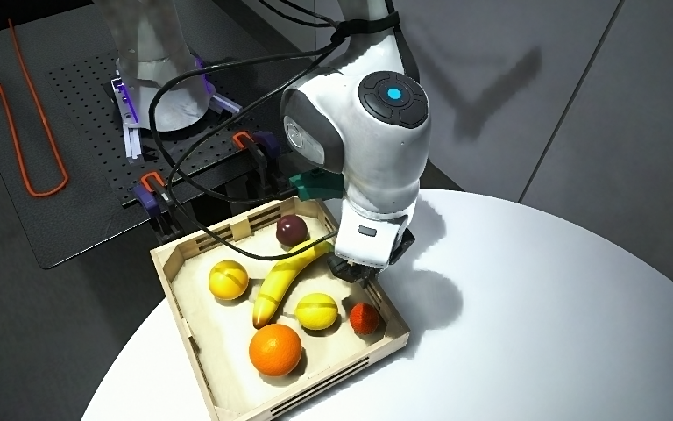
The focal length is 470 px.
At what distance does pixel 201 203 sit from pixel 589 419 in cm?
77.3

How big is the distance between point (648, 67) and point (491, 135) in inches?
21.67

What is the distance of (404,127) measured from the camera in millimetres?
433

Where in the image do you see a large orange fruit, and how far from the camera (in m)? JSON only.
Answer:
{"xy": [283, 354], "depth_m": 0.618}

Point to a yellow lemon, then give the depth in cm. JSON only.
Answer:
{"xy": [310, 317], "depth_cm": 66.7}

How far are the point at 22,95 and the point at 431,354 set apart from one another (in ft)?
3.185

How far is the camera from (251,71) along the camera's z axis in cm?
106.8

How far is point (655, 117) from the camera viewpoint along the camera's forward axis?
1128 millimetres

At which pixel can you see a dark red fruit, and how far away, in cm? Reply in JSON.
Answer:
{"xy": [296, 228], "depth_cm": 75.8}

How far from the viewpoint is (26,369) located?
1.402 metres

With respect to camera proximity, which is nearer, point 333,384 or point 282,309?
point 333,384

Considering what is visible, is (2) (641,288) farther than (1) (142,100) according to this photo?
No

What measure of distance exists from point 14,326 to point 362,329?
1339 mm

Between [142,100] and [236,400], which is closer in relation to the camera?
[236,400]

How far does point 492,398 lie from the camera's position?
65.2 cm

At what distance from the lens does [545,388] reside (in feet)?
2.170

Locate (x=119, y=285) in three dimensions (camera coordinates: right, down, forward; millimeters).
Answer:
(-725, 250, 1578)

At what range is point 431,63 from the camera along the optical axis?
1666mm

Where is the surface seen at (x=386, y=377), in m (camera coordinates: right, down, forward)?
(0.070, 0.236, 0.667)

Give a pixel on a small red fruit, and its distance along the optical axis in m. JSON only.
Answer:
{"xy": [360, 323], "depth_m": 0.670}

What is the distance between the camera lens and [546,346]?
2.294ft
